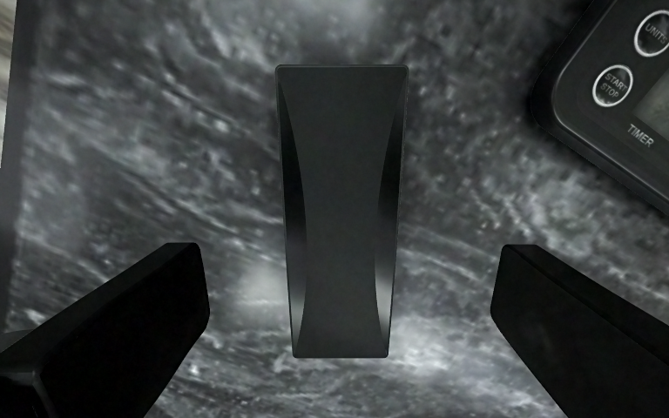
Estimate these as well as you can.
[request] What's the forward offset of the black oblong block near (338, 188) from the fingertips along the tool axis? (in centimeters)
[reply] Approximately 2.6 cm.
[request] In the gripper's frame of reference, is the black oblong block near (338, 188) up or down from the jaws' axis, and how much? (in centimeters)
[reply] Up: 1.7 cm.
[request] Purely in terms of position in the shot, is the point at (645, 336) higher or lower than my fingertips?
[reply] Lower.
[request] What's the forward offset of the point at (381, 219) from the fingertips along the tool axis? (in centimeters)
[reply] Approximately 2.5 cm.
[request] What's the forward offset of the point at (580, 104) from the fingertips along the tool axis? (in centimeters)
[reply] Approximately 3.9 cm.
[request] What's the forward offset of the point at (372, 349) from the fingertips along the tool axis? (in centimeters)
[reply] Approximately 2.6 cm.
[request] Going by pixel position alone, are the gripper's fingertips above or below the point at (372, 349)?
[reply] Above.
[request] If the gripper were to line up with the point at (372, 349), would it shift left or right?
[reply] Right.
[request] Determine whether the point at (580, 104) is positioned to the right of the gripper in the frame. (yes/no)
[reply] Yes.
